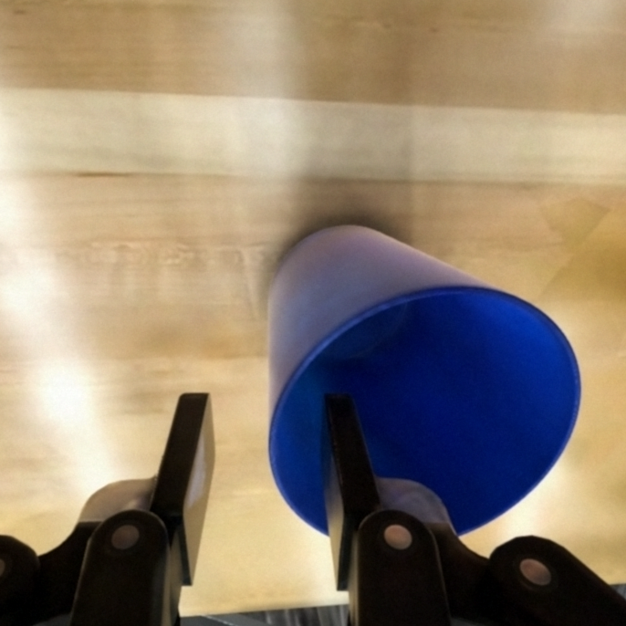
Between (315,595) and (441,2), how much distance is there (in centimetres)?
30.3

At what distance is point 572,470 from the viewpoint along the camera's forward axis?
0.917 ft

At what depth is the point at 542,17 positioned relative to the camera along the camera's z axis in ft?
0.59

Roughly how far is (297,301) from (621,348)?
0.622ft

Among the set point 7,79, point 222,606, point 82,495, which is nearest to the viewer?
point 7,79

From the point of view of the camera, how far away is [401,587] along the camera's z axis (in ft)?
0.22

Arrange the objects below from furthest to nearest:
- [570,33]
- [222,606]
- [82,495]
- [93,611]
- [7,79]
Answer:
1. [222,606]
2. [82,495]
3. [570,33]
4. [7,79]
5. [93,611]

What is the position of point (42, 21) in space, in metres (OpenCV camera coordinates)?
(-0.087, -0.092, 0.150)

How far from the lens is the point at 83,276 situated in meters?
0.18

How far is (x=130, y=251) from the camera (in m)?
0.18

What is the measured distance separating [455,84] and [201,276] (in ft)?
0.39

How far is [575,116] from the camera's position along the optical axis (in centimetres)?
19.6

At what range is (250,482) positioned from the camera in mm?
242

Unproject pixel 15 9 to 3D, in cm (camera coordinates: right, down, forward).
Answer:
(-9.4, -9.5, 14.7)

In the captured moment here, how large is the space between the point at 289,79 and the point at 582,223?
137 millimetres

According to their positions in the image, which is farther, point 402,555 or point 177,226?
point 177,226

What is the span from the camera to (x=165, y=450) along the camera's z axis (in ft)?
0.30

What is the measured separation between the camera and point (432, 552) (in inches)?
2.82

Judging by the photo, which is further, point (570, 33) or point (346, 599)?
point (346, 599)

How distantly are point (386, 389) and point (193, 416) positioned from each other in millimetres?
111

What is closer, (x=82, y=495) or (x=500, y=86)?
(x=500, y=86)

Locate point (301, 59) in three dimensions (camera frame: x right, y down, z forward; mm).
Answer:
(-5, -87, 169)

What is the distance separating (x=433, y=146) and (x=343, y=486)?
0.479 ft
